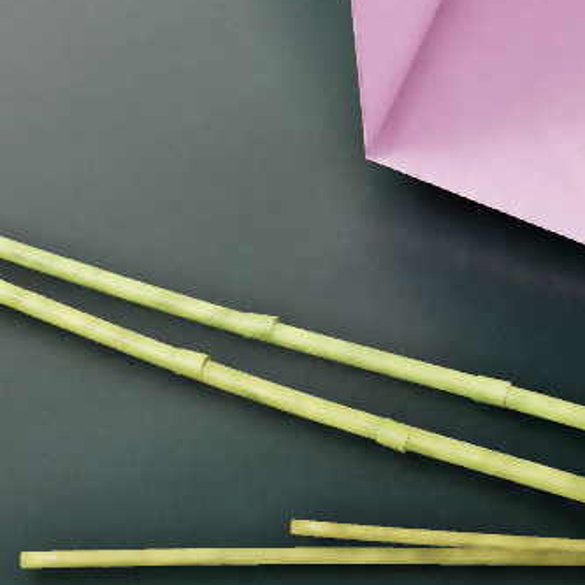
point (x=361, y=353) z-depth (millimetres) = 459
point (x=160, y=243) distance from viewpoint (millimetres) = 487
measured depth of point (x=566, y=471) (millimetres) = 447
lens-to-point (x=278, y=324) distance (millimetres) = 465
